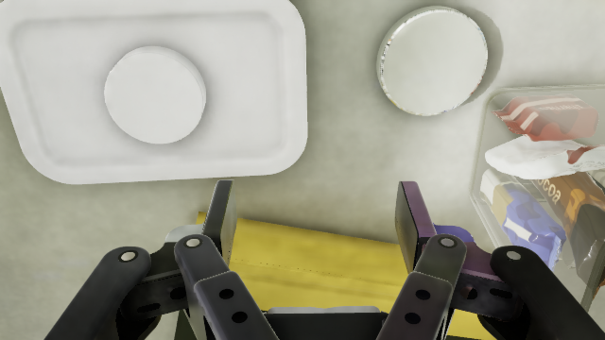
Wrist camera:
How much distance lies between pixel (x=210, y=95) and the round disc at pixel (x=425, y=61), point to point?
5.0 inches
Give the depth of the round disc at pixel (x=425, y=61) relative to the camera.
11.2 inches
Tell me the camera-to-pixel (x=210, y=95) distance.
10.5 inches
